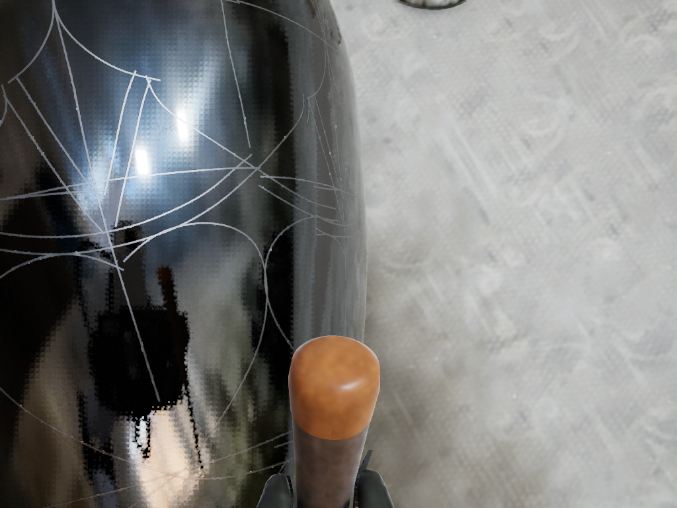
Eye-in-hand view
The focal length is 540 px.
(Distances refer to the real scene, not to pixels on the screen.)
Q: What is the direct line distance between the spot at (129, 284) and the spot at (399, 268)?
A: 0.228m.
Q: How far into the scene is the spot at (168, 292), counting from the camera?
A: 0.153m.
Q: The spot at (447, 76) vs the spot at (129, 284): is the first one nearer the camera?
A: No.
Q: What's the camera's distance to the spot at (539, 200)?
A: 0.359m.
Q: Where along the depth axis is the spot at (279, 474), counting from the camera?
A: 0.095m.
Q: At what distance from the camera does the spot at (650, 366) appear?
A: 0.340m.
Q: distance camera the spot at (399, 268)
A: 0.355m.
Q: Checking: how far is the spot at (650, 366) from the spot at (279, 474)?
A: 0.322m.
